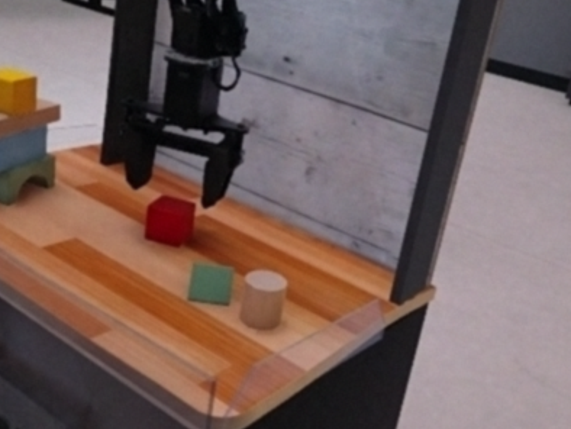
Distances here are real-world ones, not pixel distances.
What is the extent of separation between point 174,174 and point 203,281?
241 millimetres

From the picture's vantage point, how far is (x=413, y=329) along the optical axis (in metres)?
0.58

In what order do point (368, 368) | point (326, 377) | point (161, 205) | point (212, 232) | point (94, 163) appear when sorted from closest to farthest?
point (326, 377) < point (368, 368) < point (161, 205) < point (212, 232) < point (94, 163)

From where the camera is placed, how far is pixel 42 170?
62.3 centimetres

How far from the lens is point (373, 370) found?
53.7 cm

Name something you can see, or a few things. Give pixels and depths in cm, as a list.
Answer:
- yellow block [22, 90]: 57.6 cm
- red block [170, 221]: 56.3 cm
- green wooden roof block [209, 278]: 50.5 cm
- blue rectangular block [12, 148]: 58.5 cm
- natural wood cylinder [260, 287]: 46.9 cm

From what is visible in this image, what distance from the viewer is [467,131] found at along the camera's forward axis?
52.2 centimetres

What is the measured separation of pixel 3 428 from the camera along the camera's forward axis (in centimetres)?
54.0

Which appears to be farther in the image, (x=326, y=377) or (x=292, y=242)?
(x=292, y=242)

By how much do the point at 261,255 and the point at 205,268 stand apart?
84mm

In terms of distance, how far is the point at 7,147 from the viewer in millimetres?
580

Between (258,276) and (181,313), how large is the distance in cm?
5.6

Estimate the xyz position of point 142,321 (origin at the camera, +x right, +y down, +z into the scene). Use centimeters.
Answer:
(-9.1, 6.8, 46.7)

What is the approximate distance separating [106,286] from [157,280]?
1.44 inches

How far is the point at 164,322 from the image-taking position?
1.540 ft

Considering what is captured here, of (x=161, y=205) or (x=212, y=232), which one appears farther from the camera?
(x=212, y=232)

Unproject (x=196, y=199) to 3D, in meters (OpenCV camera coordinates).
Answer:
(-0.082, -0.014, 0.671)

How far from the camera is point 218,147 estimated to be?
1.765ft
